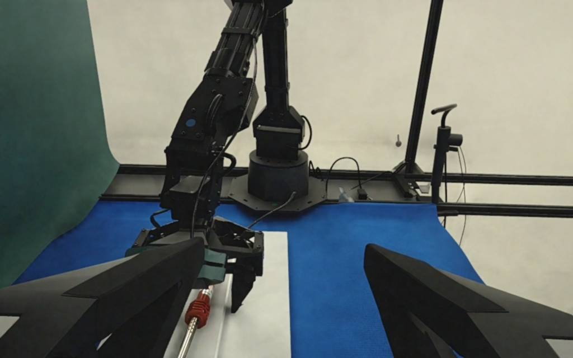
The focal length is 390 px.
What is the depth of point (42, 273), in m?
0.597
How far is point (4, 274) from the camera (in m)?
0.567
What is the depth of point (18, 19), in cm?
60.5
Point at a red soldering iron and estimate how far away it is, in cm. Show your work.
Location: (202, 300)
Edges: (184, 317), (205, 324)
Apparent size = √((205 − 184)² + (324 − 317)²) = 22 px
Physical size ≈ 2.6 cm
Distance = focal length × physical size / apparent size = 390 × 2.6 / 22 = 46.1 cm
